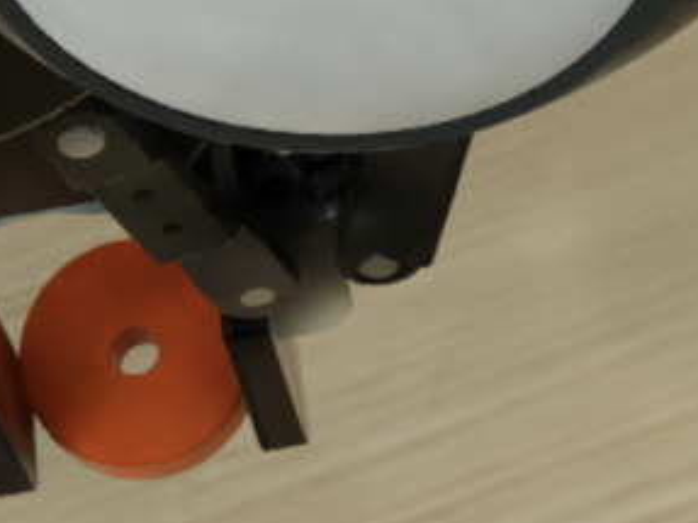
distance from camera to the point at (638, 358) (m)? 0.874
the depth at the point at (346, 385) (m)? 0.877
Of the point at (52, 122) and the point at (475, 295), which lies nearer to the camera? point at (52, 122)
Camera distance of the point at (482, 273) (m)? 0.880
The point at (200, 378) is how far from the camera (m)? 0.771
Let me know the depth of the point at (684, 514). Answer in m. 0.867
